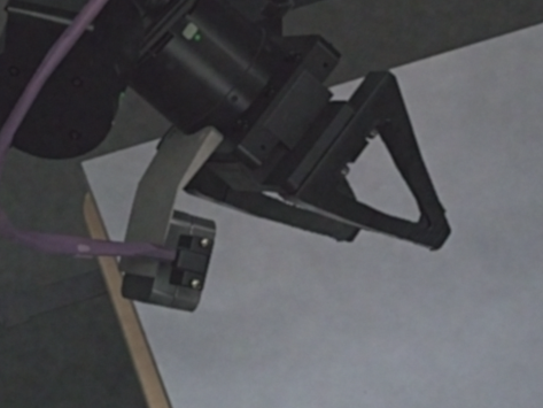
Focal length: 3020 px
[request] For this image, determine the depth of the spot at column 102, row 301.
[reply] Close to 2.3 m.
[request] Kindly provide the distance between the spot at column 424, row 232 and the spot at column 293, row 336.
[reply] Best guess: 0.3 m.
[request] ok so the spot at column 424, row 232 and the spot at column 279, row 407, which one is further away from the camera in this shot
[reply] The spot at column 279, row 407.
